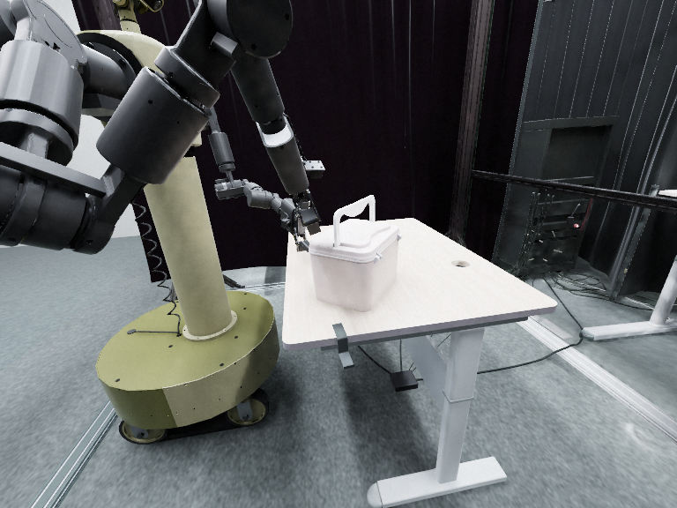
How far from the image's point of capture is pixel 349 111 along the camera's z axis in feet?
6.71

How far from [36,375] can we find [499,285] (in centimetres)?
206.8

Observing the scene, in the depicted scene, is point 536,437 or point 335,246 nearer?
point 335,246

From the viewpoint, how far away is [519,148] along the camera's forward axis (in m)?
1.78

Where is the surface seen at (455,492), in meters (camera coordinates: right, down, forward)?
(0.345, 0.704, 0.797)

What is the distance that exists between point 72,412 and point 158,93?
152.0 cm

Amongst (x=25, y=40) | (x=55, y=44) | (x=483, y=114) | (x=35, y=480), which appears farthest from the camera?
(x=483, y=114)

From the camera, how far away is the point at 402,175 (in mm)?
2191

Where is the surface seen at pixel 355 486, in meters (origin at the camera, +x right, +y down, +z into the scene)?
(0.053, 0.710, 0.825)

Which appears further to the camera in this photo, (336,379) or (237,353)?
(336,379)

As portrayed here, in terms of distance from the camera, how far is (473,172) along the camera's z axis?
6.122 feet

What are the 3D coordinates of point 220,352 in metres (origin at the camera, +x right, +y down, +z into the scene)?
(-0.388, 0.324, 0.891)

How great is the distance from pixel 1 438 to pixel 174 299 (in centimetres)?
84.9

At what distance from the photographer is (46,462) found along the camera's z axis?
94.1cm

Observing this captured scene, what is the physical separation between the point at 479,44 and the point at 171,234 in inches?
77.60

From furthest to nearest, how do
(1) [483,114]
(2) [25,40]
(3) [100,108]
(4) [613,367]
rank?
(1) [483,114] → (4) [613,367] → (3) [100,108] → (2) [25,40]

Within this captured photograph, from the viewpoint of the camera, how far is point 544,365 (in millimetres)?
1217

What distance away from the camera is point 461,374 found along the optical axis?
63.5 cm

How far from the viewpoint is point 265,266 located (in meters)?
2.42

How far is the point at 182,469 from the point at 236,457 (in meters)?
0.17

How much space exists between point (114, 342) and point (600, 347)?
2.09m

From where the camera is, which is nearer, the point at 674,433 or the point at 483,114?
the point at 674,433

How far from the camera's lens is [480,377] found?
1.18m
